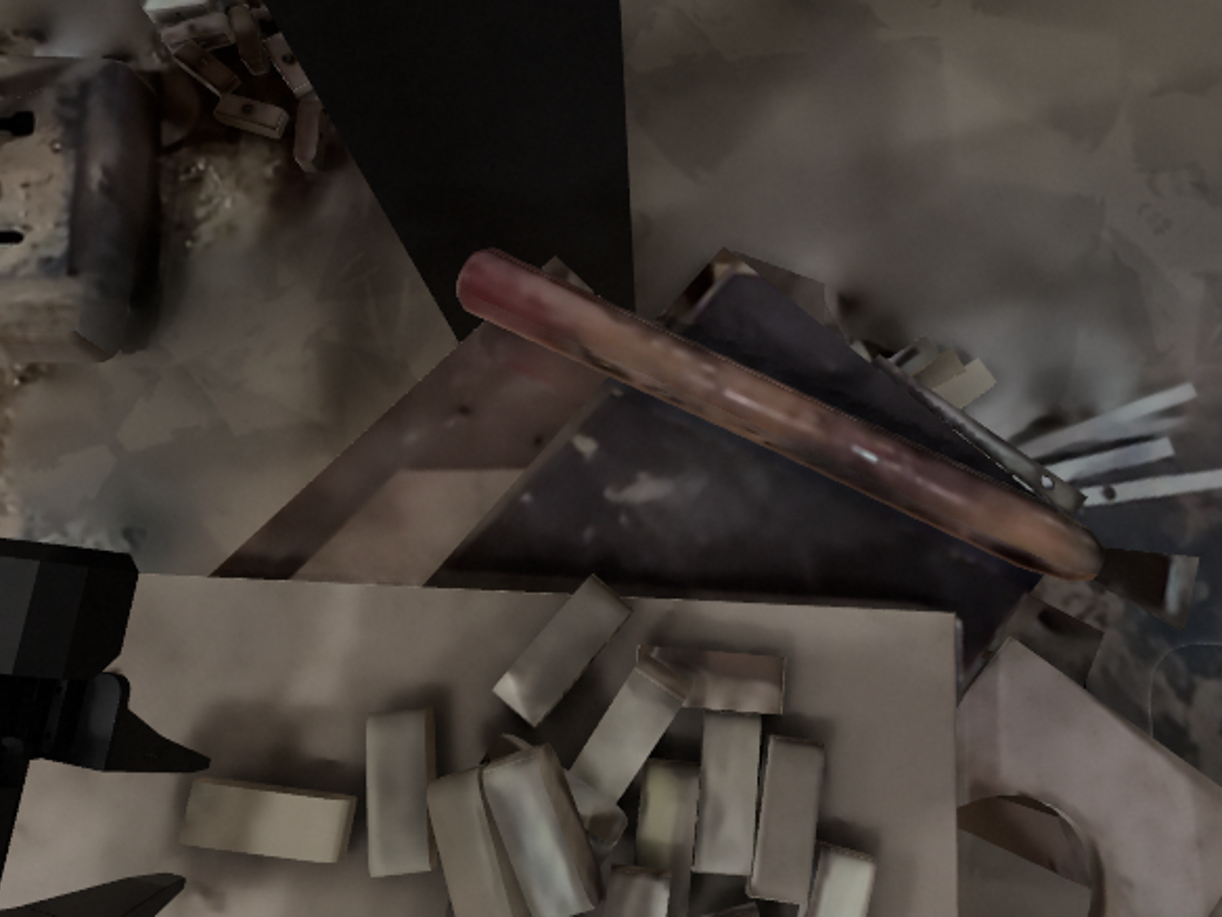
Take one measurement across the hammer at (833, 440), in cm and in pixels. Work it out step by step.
Physical size ≈ 35.8 cm
Opposite edges: (458, 275), (1190, 598)
Apparent size = √((1190 − 458)² + (598 − 275)²) = 800 px
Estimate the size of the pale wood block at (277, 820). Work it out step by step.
Physical size ≈ 6.3 cm
Opposite edges: (186, 809), (351, 830)
Apparent size = √((351 − 186)² + (830 − 809)²) = 166 px
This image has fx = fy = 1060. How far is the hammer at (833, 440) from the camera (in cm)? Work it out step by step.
Distance = focal length × physical size ÷ apparent size = 1060 × 35.8 ÷ 800 = 47.4 cm
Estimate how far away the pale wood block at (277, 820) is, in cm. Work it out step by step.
Distance = focal length × physical size ÷ apparent size = 1060 × 6.3 ÷ 166 = 40.2 cm
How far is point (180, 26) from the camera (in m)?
1.014
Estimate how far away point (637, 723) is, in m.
0.414
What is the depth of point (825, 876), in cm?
42.3
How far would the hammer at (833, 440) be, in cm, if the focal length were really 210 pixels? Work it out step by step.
Distance = focal length × physical size ÷ apparent size = 210 × 35.8 ÷ 800 = 9.4 cm
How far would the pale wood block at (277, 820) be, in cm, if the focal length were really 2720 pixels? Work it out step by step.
Distance = focal length × physical size ÷ apparent size = 2720 × 6.3 ÷ 166 = 103.2 cm
